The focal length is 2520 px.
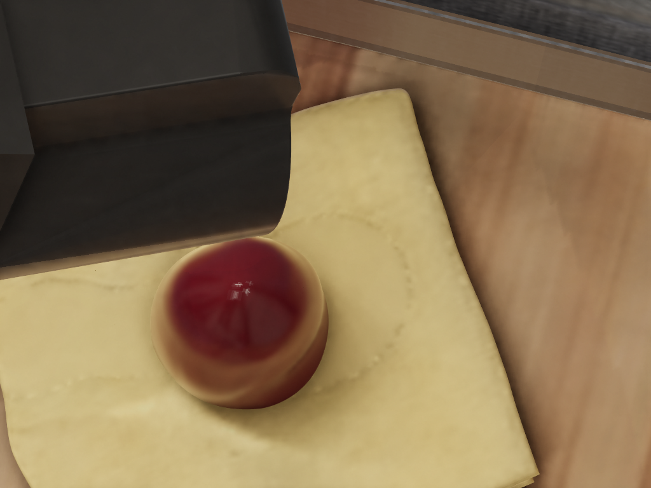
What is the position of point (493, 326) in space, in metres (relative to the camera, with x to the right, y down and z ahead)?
(0.041, 0.020, 0.607)

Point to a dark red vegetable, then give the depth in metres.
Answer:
(236, 349), 0.558 metres

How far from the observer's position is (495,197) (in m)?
0.616

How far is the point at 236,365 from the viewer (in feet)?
1.844

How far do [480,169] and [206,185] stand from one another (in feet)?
0.774

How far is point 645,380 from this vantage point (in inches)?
23.77

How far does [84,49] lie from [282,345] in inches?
8.20

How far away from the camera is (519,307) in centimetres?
60.8

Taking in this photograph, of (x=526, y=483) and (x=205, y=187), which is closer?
(x=205, y=187)

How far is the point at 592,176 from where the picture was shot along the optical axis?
617mm

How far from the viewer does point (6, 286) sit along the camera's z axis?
1.961 feet

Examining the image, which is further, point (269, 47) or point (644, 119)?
point (644, 119)

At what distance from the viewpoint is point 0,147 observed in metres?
0.353

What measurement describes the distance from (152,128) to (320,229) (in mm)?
227

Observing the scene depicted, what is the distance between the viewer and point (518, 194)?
24.26 inches

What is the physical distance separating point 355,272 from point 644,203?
0.245 ft

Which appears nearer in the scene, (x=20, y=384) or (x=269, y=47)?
(x=269, y=47)

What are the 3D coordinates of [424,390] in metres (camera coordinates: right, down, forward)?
(0.023, 0.034, 0.592)
